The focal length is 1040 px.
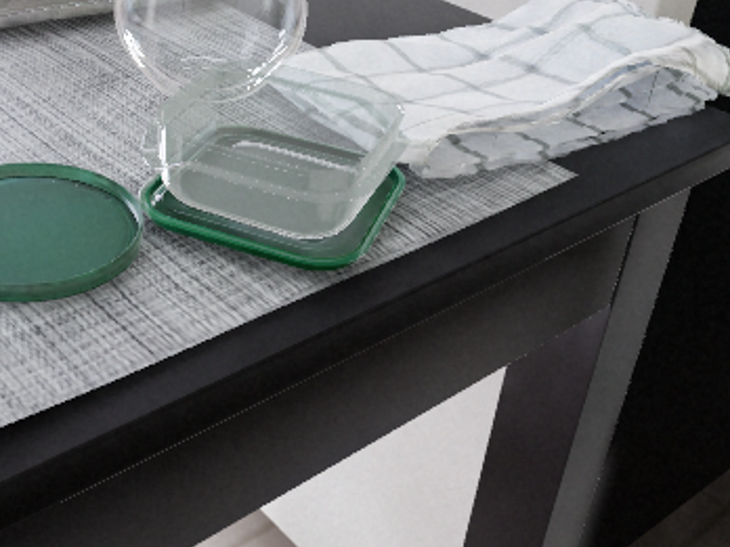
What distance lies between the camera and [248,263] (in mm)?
378

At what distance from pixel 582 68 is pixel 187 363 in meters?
0.280

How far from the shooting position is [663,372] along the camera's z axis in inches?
43.24

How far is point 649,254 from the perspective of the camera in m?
0.565

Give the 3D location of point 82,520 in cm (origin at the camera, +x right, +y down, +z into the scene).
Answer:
(-9.1, 8.0, 33.5)

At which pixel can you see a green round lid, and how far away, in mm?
(80,214), 382 mm

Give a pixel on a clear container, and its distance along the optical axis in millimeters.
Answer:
[305, 154], 436 millimeters

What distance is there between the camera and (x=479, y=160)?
1.485 ft

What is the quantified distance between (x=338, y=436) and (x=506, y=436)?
0.242 m

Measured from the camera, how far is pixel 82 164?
1.380ft

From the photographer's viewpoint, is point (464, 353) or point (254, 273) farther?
point (464, 353)

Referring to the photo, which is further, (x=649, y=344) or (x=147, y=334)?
(x=649, y=344)

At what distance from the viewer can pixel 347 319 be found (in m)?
0.361

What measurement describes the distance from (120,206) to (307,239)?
0.073 meters

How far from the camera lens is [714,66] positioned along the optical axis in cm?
50.9

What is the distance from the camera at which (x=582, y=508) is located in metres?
0.680

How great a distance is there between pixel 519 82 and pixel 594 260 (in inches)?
3.66

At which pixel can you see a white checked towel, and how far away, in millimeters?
[559, 70], 519 millimeters

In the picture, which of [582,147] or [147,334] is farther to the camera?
[582,147]

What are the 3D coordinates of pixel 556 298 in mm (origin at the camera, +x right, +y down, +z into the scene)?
(89, 11, 512)
